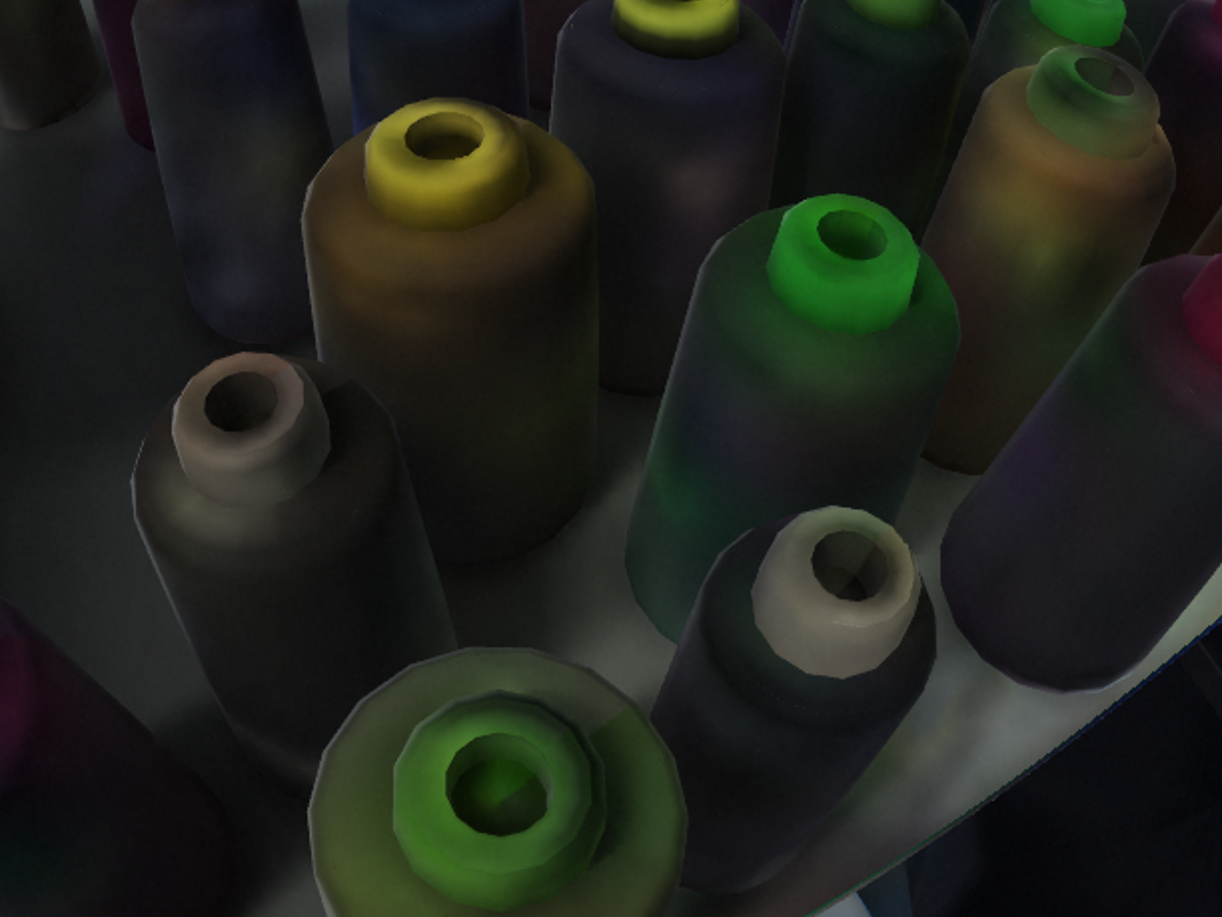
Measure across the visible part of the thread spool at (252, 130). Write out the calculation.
Real span ≈ 5.1 cm
Edges: (155, 152), (325, 114)
Span in pixels = √((325 − 155)² + (152 − 114)²) = 174 px
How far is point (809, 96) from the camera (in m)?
0.28
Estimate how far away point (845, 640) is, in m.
0.14
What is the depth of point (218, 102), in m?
0.27
